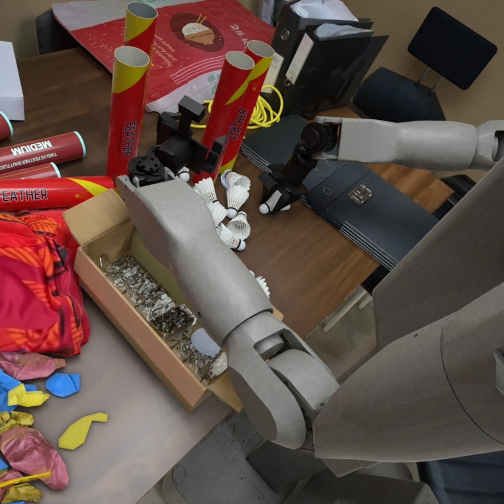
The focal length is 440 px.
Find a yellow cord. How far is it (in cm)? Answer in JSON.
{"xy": [263, 104], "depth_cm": 137.2}
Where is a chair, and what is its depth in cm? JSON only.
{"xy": [454, 49], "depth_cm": 215.6}
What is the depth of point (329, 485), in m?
1.092
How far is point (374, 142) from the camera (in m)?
0.929
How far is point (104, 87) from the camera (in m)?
1.202
